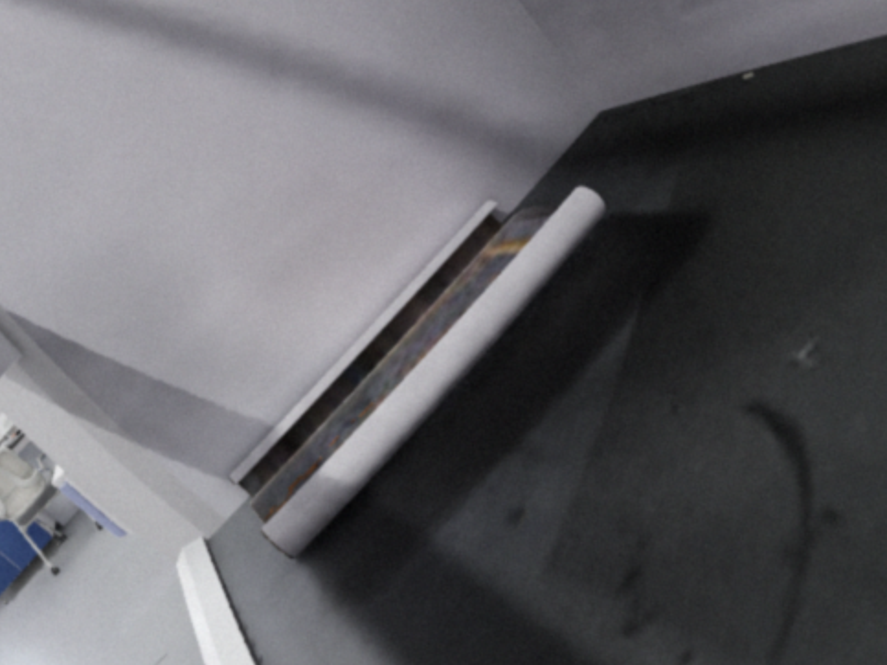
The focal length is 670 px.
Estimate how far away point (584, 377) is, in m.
0.451
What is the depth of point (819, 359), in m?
0.309
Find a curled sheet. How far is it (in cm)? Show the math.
Location: (458, 300)
Opposite edges: (260, 519), (553, 207)
Size in the image = sqrt((553 - 260)^2 + (519 - 207)^2) = 428 px
Actual size ≈ 41.7 cm
Depth = focal length * actual size / size in the image = 670 * 41.7 / 428 = 65.3 cm
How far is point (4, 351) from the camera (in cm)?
51.2
